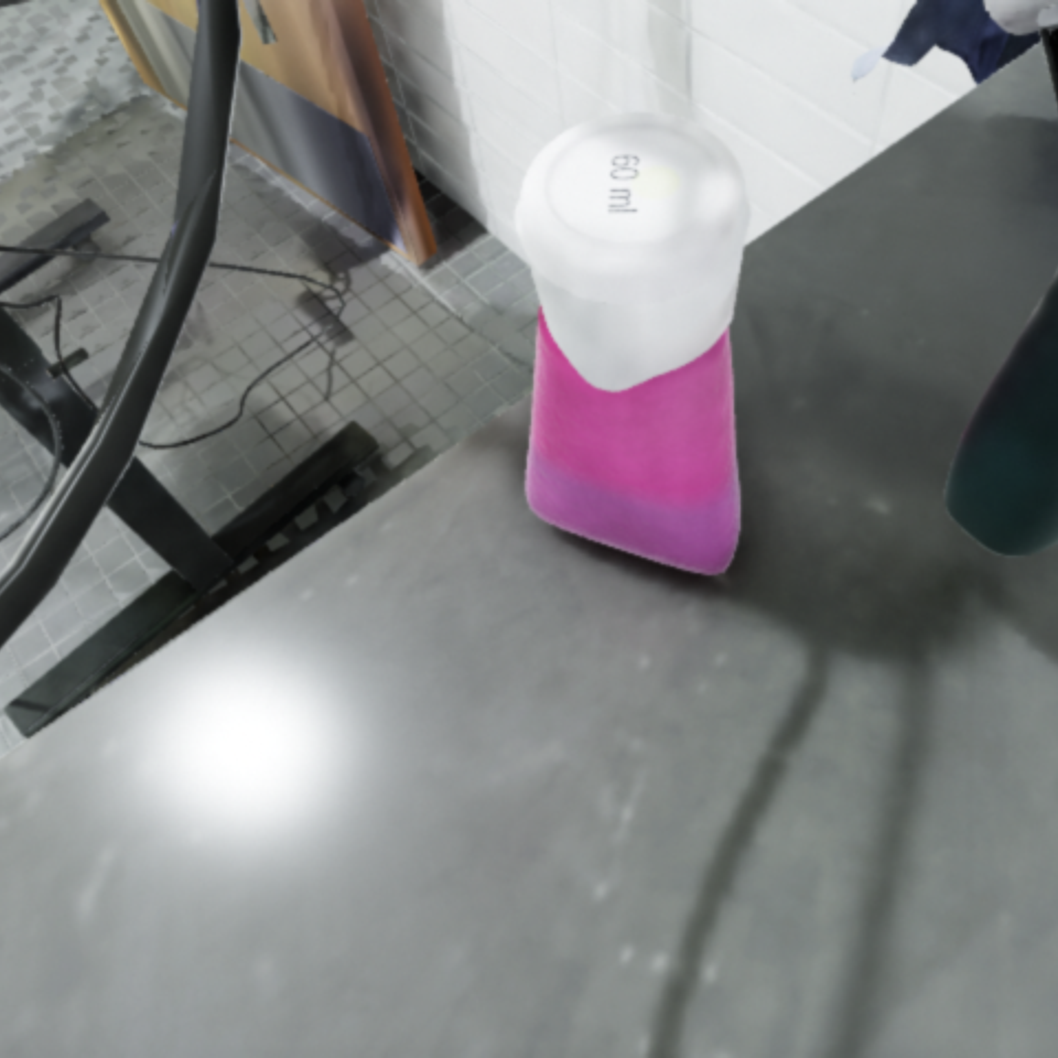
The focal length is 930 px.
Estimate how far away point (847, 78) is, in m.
0.764
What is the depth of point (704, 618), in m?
0.225
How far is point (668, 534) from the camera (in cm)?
21.1
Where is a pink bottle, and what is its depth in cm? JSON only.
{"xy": [602, 219], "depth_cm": 15.0}
